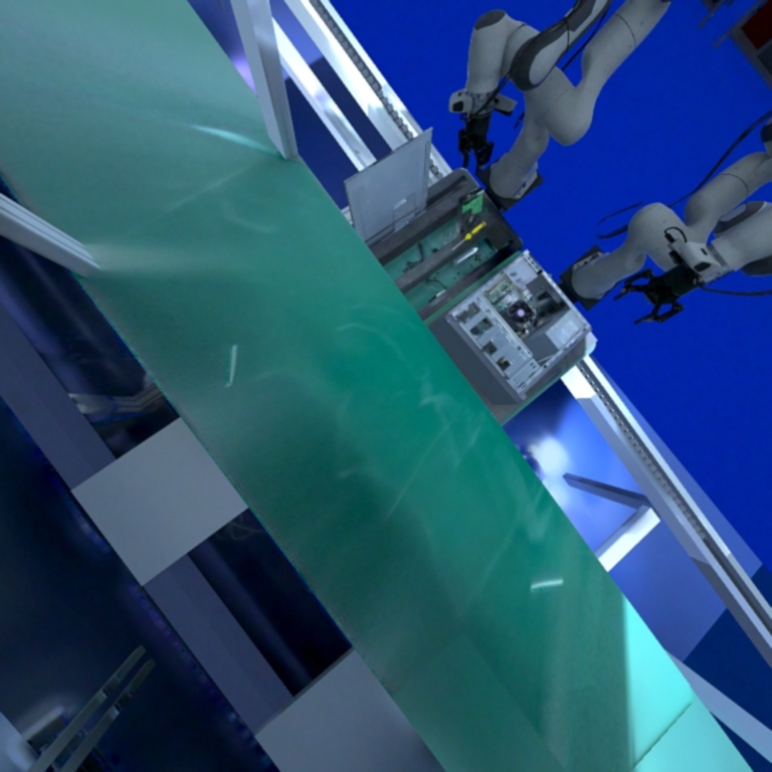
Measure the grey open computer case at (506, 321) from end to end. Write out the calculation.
Physical size: about 35.0 cm
Opposite edges: (478, 288), (548, 370)
Size in pixels = sqrt((548 - 478)^2 + (370 - 288)^2) = 108 px
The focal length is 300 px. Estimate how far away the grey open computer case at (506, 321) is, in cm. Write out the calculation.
Depth = focal length * physical size / size in pixels = 300 * 35.0 / 108 = 97.2 cm
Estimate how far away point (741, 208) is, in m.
0.699
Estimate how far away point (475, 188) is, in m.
1.186
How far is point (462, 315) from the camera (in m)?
1.012
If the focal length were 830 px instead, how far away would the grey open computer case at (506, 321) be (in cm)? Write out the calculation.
Depth = focal length * physical size / size in pixels = 830 * 35.0 / 108 = 269.0 cm
